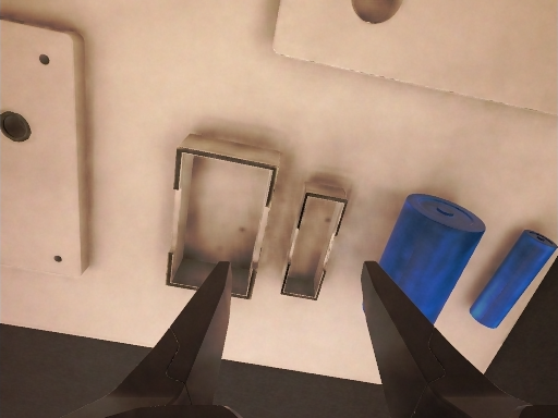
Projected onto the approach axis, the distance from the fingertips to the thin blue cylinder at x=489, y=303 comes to 1.9 centimetres.
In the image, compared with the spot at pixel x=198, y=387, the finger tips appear higher.
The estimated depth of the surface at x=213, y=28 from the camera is 14.1 centimetres.
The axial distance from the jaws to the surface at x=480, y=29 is 4.3 centimetres.
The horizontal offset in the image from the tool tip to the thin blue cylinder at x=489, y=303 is 9.5 centimetres to the right.
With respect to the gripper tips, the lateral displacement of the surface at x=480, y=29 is 6.2 centimetres to the right.
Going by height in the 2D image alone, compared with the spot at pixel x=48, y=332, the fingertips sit higher.
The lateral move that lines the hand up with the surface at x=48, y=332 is 14.1 centimetres to the left.
